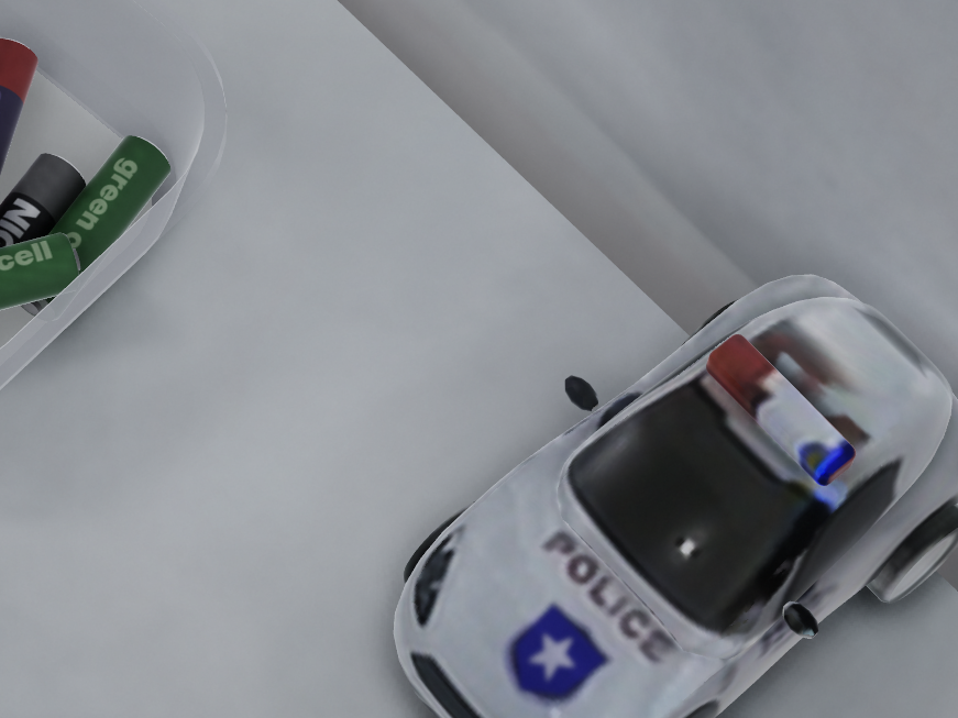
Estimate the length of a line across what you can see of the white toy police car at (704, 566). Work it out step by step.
Real span ≈ 6.9 cm
Opposite edges: (588, 416), (776, 660)
Apparent span = sqrt((776 - 588)^2 + (660 - 416)^2) = 308 px
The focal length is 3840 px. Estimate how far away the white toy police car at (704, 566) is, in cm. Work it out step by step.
Distance from the camera = focal length * real span / apparent span = 3840 * 6.9 / 308 = 86.0 cm
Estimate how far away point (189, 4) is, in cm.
95.2
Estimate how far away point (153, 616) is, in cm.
87.3
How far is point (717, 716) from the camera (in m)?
0.873
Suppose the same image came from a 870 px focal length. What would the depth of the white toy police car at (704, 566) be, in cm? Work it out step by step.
Distance from the camera = focal length * real span / apparent span = 870 * 6.9 / 308 = 19.5 cm
